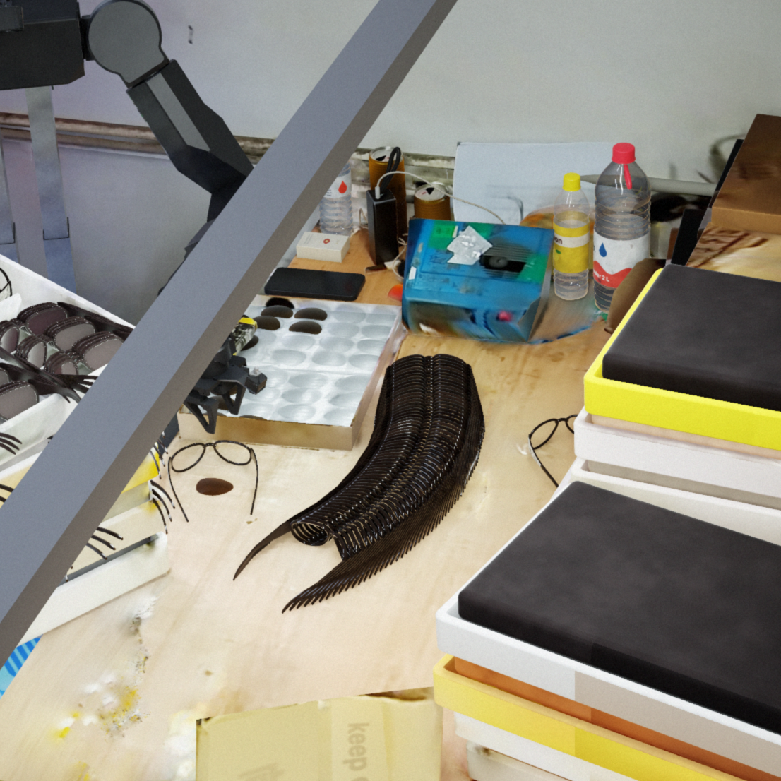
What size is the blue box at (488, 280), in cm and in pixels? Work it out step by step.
True size ~ 25.6 cm
Edges: (404, 274), (550, 286)
Apparent size = sqrt((550 - 404)**2 + (286 - 274)**2) = 146 px
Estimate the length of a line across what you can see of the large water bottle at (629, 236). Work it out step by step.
True size ~ 9.7 cm
Edges: (593, 236), (650, 237)
Apparent size = sqrt((650 - 593)**2 + (237 - 236)**2) = 57 px
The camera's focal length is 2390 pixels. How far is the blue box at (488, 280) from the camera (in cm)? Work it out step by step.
Distance = focal length * true size / apparent size = 2390 * 25.6 / 146 = 419.1 cm
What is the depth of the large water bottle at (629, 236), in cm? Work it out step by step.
Distance = focal length * true size / apparent size = 2390 * 9.7 / 57 = 406.7 cm
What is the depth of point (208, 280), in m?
2.086
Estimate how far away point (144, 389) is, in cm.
194.4
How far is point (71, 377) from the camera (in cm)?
331.9
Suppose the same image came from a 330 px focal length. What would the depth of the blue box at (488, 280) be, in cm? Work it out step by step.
Distance = focal length * true size / apparent size = 330 * 25.6 / 146 = 57.9 cm
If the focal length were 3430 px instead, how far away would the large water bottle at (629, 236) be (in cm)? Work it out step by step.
Distance = focal length * true size / apparent size = 3430 * 9.7 / 57 = 583.7 cm
